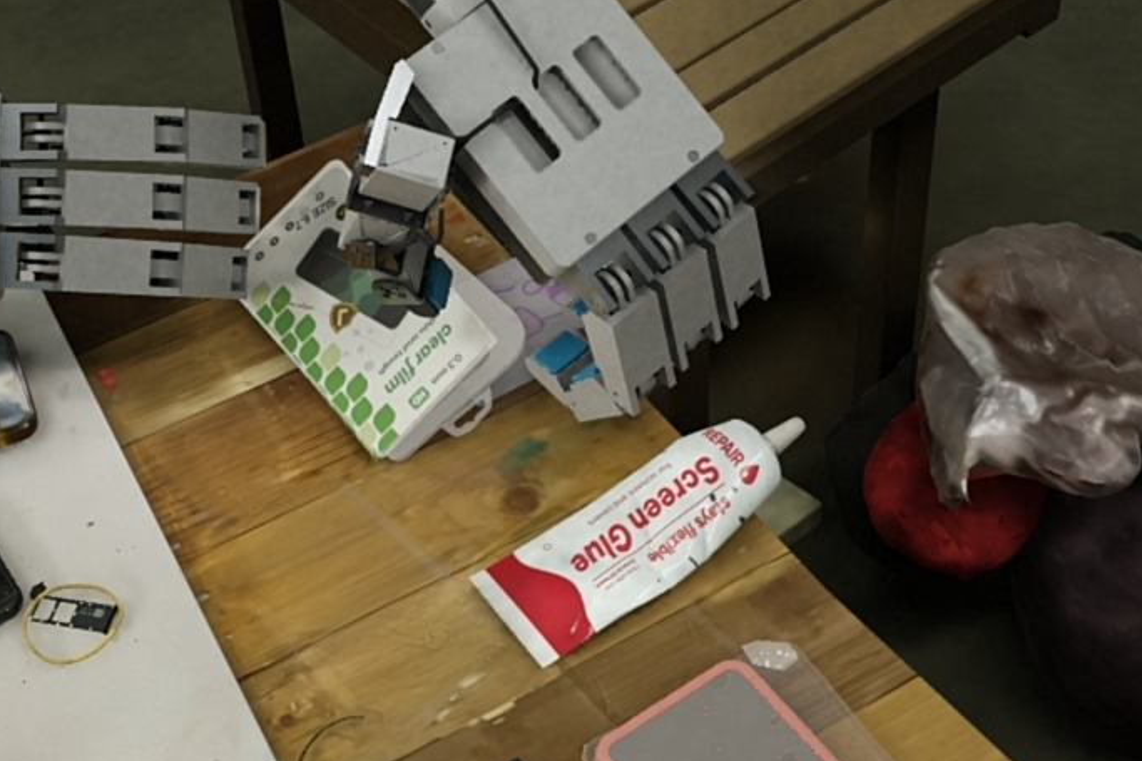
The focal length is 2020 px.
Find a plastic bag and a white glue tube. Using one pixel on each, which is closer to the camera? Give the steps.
Plastic bag: at (1025, 301), depth ≈ 160.3 cm
White glue tube: at (662, 505), depth ≈ 94.3 cm
Comparison: 94.3 < 160.3
Closer to the camera: white glue tube
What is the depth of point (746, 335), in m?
2.084
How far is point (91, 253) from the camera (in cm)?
96.9
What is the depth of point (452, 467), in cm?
99.8
